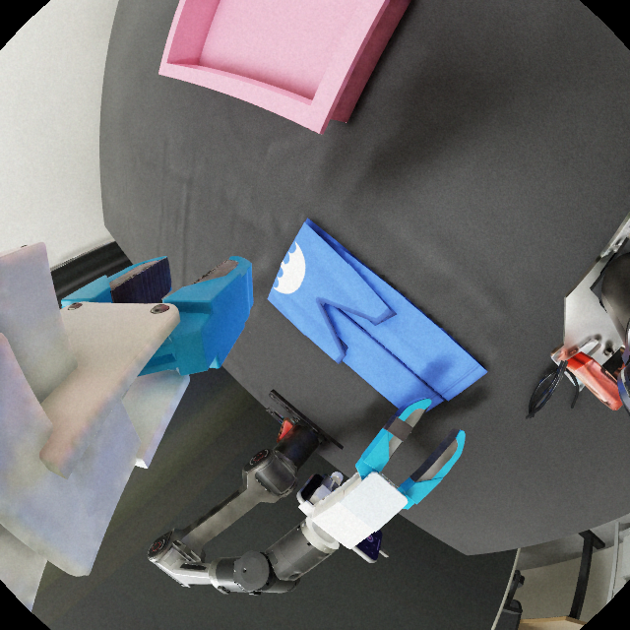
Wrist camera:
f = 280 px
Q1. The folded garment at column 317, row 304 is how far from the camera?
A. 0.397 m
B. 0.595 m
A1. A

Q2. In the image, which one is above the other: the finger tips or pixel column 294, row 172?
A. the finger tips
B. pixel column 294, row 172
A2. B

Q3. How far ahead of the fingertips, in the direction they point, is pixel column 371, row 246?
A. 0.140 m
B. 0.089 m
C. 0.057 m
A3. A

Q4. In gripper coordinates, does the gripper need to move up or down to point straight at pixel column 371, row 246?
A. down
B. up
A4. A

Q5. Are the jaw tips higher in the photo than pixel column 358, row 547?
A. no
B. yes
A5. B

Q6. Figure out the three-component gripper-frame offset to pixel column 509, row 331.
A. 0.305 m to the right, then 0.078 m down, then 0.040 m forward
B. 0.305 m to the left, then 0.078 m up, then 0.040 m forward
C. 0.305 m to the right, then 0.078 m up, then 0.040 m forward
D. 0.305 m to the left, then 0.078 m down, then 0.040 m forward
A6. A

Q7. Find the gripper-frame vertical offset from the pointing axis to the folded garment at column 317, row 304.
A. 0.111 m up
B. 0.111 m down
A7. B

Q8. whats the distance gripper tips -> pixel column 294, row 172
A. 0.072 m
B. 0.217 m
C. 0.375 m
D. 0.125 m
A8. B

